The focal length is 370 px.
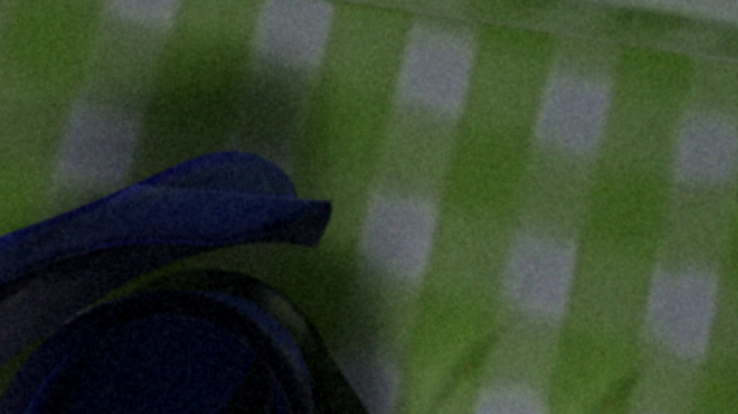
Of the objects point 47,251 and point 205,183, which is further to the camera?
point 205,183

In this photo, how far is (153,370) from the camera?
0.102 metres

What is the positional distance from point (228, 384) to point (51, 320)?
5.8cm

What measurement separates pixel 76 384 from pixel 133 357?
24 mm

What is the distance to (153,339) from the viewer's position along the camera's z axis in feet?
0.340

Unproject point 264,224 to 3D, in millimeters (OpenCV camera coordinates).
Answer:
(-20, 4, 64)

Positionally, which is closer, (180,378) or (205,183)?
(205,183)

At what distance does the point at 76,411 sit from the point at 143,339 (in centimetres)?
2.6

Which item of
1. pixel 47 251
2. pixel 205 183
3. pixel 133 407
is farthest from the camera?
pixel 133 407

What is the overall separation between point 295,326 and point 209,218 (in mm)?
68

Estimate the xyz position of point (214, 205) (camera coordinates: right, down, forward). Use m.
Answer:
(-0.030, 0.000, 0.064)

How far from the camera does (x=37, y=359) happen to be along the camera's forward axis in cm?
6.3

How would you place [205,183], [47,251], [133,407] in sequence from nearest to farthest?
[47,251] < [205,183] < [133,407]

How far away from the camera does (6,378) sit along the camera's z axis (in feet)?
0.303

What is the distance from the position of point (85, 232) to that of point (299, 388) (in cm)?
5.2

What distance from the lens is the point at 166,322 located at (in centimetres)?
10.6

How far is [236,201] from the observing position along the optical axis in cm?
6.6

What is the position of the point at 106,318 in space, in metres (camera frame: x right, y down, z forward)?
(-0.058, 0.024, 0.068)

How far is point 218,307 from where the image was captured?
0.245ft

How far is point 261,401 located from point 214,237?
0.034 m

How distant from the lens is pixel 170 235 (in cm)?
5.8

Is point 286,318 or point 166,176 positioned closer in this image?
point 166,176

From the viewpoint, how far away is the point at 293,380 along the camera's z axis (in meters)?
0.075
